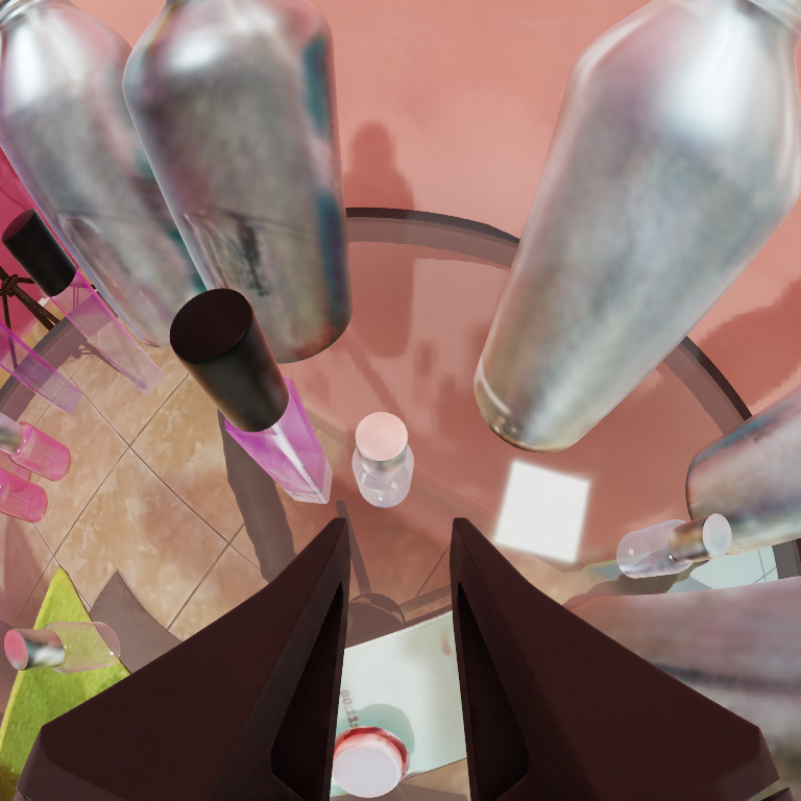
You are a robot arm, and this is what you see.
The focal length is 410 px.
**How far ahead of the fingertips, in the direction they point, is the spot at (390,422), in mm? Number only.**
44

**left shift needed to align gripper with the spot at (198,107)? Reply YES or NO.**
YES

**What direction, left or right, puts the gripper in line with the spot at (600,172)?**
right

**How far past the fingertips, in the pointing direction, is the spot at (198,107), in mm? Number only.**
39

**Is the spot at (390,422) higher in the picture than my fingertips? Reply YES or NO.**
YES

